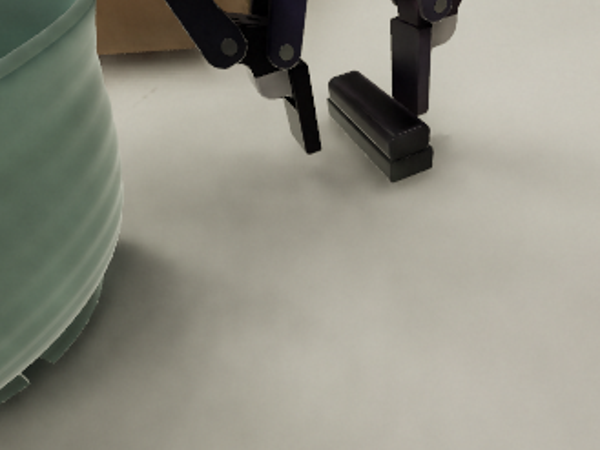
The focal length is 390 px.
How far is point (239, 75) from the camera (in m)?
0.26
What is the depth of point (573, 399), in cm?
9.7
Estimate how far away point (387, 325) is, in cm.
11.8
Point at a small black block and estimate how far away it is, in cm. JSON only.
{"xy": [358, 117], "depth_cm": 17.1}
